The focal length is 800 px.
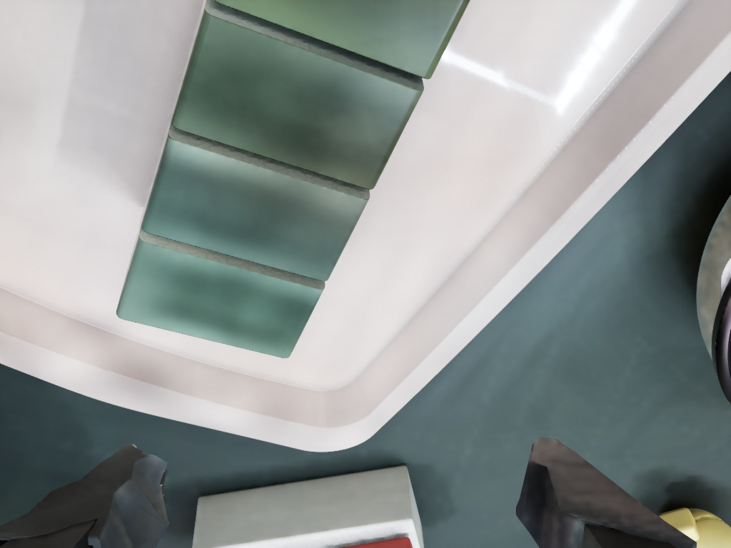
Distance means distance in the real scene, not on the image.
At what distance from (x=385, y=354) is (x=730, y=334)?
8.9 cm

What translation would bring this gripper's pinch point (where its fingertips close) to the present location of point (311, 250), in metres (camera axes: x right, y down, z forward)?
(-0.007, -0.040, 0.009)

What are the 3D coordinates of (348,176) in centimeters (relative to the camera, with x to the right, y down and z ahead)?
(-0.3, -1.7, 14.4)

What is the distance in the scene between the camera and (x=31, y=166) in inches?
7.19

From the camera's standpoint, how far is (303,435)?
23.7 cm

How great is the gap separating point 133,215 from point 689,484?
0.701 feet

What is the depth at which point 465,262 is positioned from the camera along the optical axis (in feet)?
0.68

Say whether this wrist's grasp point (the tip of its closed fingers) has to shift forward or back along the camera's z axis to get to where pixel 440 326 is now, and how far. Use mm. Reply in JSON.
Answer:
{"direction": "forward", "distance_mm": 67}

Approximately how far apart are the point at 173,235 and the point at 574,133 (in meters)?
0.09

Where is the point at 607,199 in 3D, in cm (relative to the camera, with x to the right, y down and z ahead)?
(5.6, -1.7, 18.5)

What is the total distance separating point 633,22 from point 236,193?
9.1 centimetres

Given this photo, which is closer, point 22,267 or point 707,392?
point 22,267

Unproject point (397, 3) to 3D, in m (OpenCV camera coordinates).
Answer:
(0.005, -0.042, 0.123)

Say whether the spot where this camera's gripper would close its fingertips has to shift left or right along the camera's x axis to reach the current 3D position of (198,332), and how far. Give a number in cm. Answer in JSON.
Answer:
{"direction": "left", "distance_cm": 3.1}

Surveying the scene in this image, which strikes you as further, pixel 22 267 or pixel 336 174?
pixel 22 267

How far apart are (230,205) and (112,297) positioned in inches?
3.05

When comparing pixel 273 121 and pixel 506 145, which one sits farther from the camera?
pixel 506 145

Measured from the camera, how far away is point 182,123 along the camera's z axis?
13.5 cm

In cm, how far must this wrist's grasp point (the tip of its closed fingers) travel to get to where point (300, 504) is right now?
12.5

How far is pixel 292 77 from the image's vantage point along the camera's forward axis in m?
0.13

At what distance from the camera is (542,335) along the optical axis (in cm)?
23.1

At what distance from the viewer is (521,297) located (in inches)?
8.70

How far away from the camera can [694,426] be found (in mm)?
263

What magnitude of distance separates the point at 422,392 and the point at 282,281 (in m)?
0.10

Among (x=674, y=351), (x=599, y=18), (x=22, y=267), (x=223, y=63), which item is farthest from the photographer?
(x=674, y=351)

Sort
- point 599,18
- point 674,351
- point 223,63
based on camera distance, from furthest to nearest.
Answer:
point 674,351, point 599,18, point 223,63

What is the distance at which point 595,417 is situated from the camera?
257mm
